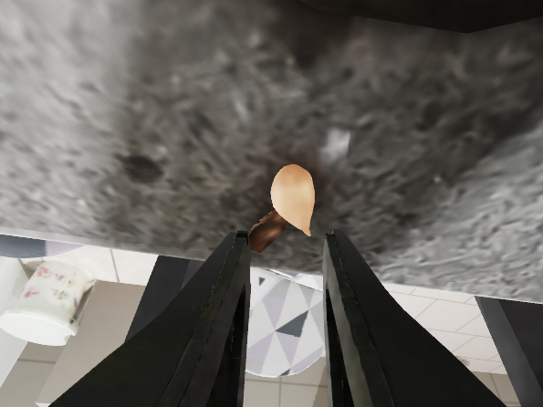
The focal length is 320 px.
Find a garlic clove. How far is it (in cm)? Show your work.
Location: (288, 185)
Opposite edges: (272, 200), (314, 200)
Size in the image = 314 − 272 = 42 px
Physical size ≈ 1.4 cm
Depth = focal length × physical size / size in the image = 320 × 1.4 / 42 = 10.7 cm
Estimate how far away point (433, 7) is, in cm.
7.2
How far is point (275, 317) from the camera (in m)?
0.723
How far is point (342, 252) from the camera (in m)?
0.075
